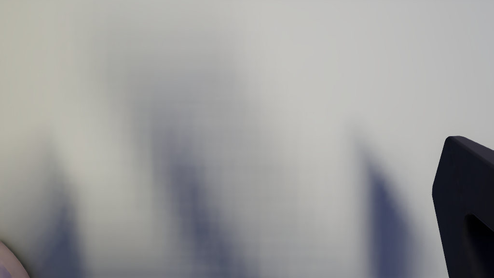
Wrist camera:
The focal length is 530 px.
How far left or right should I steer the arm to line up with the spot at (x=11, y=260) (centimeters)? 6.6 cm left
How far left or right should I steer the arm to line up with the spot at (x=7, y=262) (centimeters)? 6.6 cm left
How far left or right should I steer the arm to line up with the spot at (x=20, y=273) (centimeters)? 6.3 cm left
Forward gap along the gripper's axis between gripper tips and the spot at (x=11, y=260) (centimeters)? 3.4 cm
